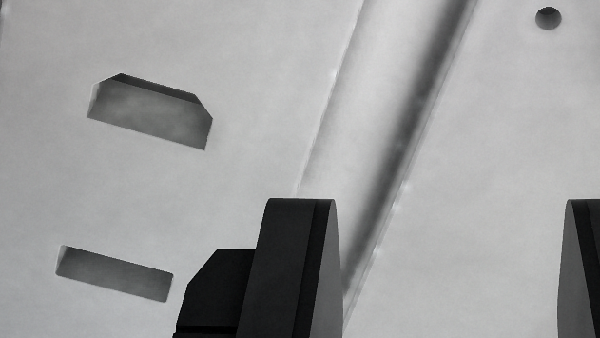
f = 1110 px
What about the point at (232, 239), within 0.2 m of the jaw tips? yes
